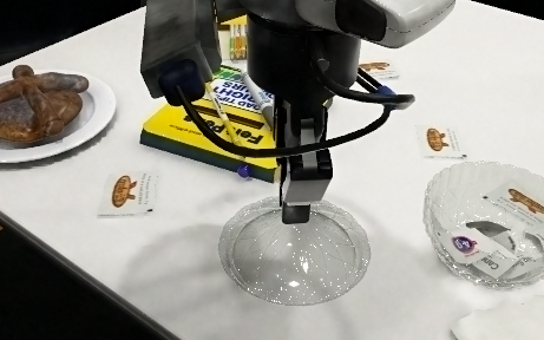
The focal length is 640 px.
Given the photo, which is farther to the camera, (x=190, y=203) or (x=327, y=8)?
(x=190, y=203)

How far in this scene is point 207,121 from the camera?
68.7cm

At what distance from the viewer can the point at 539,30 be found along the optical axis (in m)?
0.924

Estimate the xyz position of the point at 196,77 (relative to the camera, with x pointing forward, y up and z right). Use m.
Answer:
(0.326, 0.048, -0.039)

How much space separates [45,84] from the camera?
695 millimetres

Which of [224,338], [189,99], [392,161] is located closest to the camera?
[189,99]

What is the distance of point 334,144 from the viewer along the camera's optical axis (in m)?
0.373

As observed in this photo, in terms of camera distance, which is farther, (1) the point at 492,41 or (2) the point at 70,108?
(1) the point at 492,41

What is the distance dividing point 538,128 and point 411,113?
0.143 m

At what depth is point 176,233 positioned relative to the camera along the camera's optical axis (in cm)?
57.7

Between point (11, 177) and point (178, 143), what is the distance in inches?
6.62

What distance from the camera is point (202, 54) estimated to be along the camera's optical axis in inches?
13.06

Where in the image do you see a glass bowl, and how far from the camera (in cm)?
(522,203), 57.4 cm

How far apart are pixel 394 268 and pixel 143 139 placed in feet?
0.980

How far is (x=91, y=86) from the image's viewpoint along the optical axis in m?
0.758

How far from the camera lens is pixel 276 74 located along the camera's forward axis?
15.53 inches

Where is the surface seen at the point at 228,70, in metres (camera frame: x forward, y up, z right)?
(0.778, 0.123, -0.054)

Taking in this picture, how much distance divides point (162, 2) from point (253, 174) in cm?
27.5

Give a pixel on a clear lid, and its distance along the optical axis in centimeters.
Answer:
[325, 262], 50.0 centimeters

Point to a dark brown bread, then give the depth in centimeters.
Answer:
[37, 98], 66.8 centimeters
